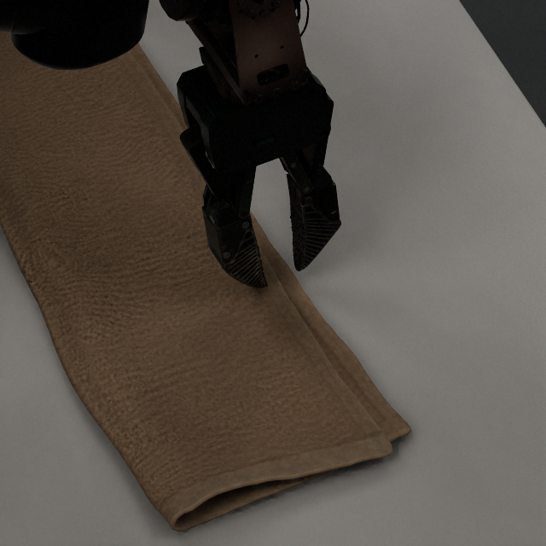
Q1. Say the depth of the spot at 525,166. In inches, please. Answer in JSON.
A1. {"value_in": 45.9}

Q2. How far apart are the spot at 438,300 and the spot at 401,380 in real space, point to point (inches)? Answer in JSON.
A2. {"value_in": 3.1}

Q3. From where the camera stands, is the spot at 521,481 or the spot at 418,151 closer? Answer in JSON.
A3. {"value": "spot at 521,481"}

Q4. How far is the spot at 525,166 located from the spot at 418,151 (inches)? Answer in JSON.
A4. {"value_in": 3.2}

Q5. Determine whether the spot at 98,265 is positioned at a distance of less than 84 inches from the camera. Answer in JSON.
A5. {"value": true}

Q6. depth of the spot at 438,300
In inches, please. Answer in JSON.
A6. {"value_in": 42.1}

Q7. Give me the direct distance from the spot at 98,265 to the spot at 521,481. In inches, please. Answer in JSON.
A7. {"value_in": 13.4}

